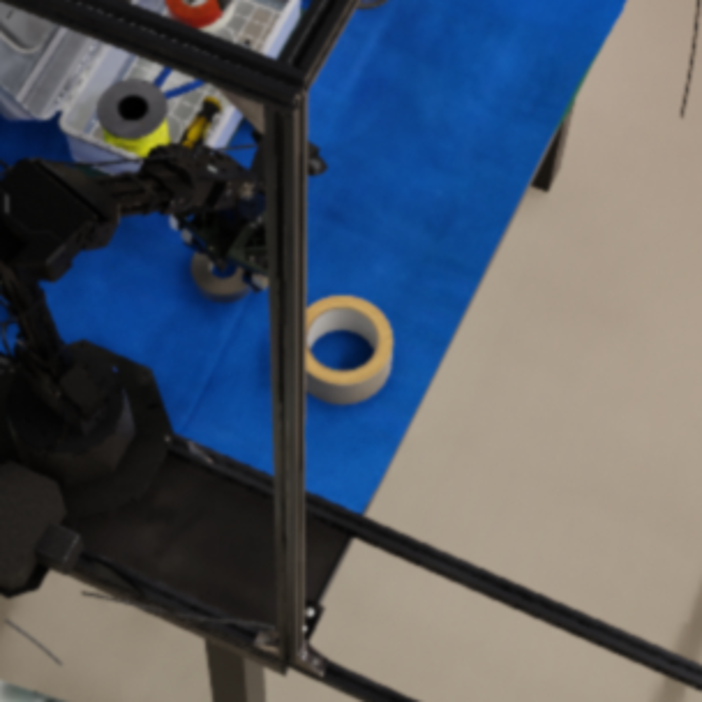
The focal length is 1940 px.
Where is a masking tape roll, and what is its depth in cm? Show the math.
Position in the image: (361, 324)
Edges: (347, 404), (350, 296)
Apparent span = √((350 − 347)² + (404 − 296)²) = 108 px
Physical span ≈ 11.9 cm
Distance = focal length × physical span / apparent span = 1940 × 11.9 / 108 = 213.8 cm
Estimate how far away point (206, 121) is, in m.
2.26
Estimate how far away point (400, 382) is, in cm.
213.6
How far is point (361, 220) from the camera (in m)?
2.23
